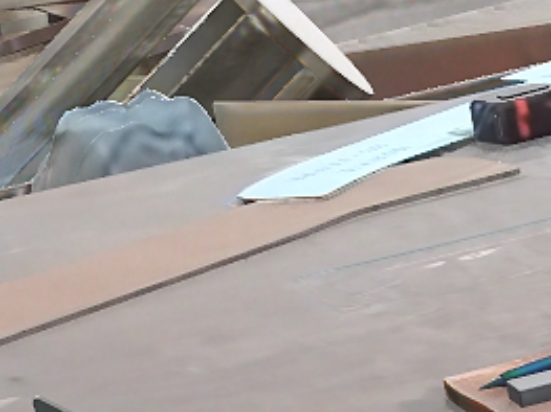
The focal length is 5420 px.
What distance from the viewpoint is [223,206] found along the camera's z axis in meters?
4.324

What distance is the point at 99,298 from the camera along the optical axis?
13.315ft

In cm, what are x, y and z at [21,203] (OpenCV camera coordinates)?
(-20.9, -0.2, 448.2)

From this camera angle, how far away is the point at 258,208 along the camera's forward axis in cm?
426.5

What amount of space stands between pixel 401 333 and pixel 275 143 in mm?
761

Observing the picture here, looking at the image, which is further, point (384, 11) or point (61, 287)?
point (384, 11)

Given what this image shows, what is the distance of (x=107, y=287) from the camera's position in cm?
408.8

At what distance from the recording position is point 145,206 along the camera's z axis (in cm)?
438.0

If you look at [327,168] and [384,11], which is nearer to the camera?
[327,168]

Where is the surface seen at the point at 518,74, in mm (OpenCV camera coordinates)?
(207, -112, 4616)

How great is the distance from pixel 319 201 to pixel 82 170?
37.1 centimetres

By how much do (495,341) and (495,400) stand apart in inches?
8.30

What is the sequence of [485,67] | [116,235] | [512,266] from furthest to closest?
[485,67]
[116,235]
[512,266]

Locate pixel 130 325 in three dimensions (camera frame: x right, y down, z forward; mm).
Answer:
(-106, 87, 3975)

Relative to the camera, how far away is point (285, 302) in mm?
3953

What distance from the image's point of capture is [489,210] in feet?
13.536

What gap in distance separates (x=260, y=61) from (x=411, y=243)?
665 millimetres

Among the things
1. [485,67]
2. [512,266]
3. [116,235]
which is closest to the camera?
[512,266]

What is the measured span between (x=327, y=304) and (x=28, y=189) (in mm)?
758

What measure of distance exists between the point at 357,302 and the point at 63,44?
36.28 inches

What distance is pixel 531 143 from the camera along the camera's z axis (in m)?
4.340

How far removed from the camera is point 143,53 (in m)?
4.727
